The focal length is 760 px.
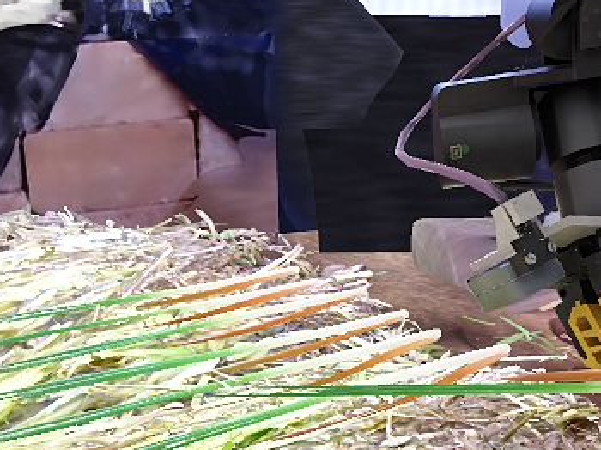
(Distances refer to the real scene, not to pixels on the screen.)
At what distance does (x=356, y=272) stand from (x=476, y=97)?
60.0cm

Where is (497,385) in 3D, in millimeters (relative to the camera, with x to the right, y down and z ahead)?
(109, 90, 440)

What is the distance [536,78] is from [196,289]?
503 mm

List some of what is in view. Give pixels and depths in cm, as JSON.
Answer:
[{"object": "green stalk", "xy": [176, 363], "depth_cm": 67.7}]

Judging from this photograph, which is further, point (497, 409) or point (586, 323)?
point (497, 409)

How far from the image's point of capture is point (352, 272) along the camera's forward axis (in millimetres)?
1095

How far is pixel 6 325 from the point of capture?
31.45 inches

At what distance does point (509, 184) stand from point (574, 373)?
6.14 inches

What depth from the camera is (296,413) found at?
614mm

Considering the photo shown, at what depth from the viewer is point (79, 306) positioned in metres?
0.86

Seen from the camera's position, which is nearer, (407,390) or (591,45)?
(407,390)

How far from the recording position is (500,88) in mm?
524

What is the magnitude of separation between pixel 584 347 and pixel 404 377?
0.569 feet

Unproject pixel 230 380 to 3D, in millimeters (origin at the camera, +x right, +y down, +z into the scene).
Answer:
(-59, 131, 636)

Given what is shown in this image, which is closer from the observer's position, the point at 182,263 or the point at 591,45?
the point at 591,45

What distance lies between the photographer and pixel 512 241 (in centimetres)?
46.4

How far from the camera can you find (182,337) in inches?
33.16

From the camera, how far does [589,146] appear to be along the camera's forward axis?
51.3 centimetres
